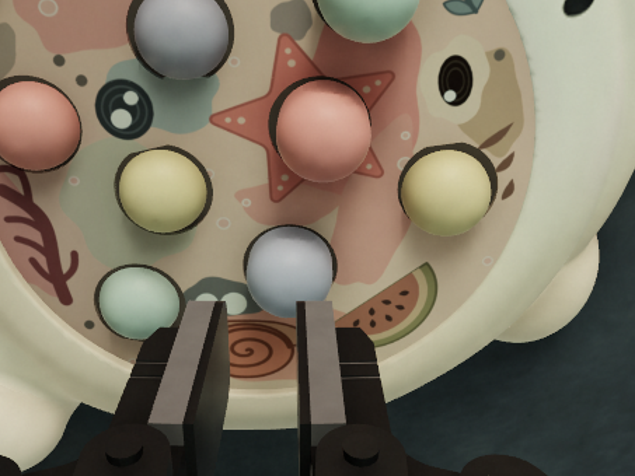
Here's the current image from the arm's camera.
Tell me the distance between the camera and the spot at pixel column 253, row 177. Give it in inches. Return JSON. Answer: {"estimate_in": 7.3}
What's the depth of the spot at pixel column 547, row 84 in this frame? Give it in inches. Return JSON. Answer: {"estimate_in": 6.9}
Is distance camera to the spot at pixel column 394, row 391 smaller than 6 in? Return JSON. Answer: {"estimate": false}
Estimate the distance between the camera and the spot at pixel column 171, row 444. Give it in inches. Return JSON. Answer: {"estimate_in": 4.3}
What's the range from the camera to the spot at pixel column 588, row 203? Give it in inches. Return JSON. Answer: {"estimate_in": 7.7}
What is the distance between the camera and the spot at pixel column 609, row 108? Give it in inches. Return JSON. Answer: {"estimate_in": 7.3}
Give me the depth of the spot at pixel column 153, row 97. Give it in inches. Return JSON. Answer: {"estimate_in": 6.9}
